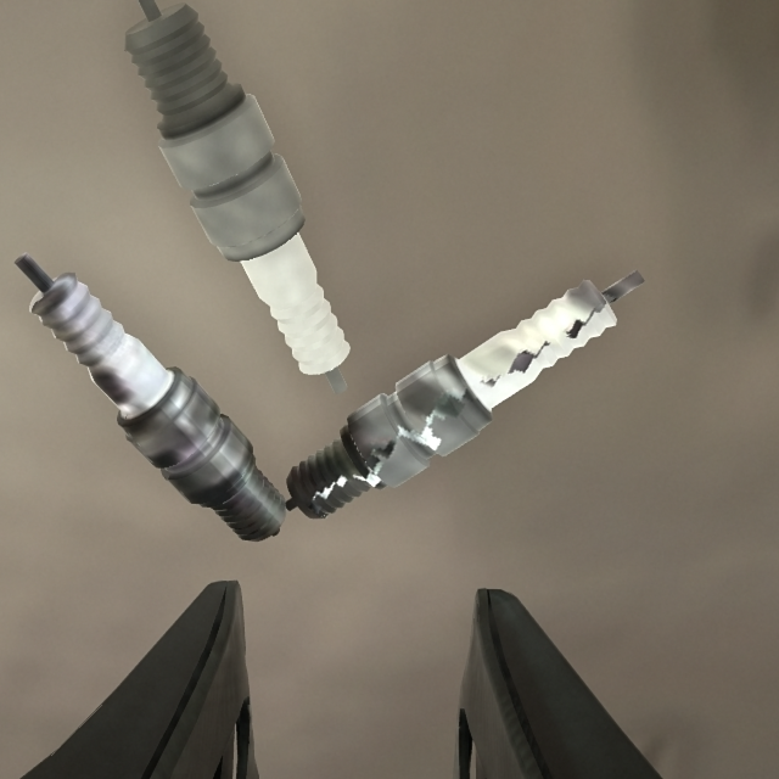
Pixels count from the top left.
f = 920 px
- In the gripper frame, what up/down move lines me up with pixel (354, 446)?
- down: 3 centimeters
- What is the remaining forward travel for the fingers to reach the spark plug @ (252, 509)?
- approximately 8 centimeters
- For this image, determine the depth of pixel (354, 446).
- approximately 19 centimeters
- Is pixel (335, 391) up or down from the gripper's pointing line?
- down
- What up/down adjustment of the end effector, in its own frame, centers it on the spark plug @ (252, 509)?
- down: 5 centimeters
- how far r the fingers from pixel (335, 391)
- approximately 9 centimeters
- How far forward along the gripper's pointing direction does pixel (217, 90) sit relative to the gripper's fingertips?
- approximately 8 centimeters
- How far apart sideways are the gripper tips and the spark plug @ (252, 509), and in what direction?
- left: 2 centimeters
